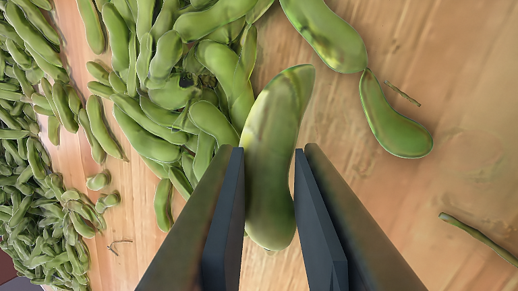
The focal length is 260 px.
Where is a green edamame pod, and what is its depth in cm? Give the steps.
Position in the image: (340, 50)
Edge pixels: (310, 44), (341, 18)
Size in the image = √((341 - 310)² + (44 - 18)²) = 40 px
Real size ≈ 1.4 cm
Distance = focal length × real size / size in the image = 260 × 1.4 / 40 = 9.1 cm
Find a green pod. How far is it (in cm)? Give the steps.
Position in the image: (272, 229)
Edge pixels: (260, 245), (282, 70)
Size in the image = √((282 - 260)² + (245 - 70)²) = 176 px
Real size ≈ 5.3 cm
Distance = focal length × real size / size in the image = 260 × 5.3 / 176 = 7.8 cm
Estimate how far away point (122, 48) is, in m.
0.15
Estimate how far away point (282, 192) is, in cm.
7.6
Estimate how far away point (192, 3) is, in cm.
11.0
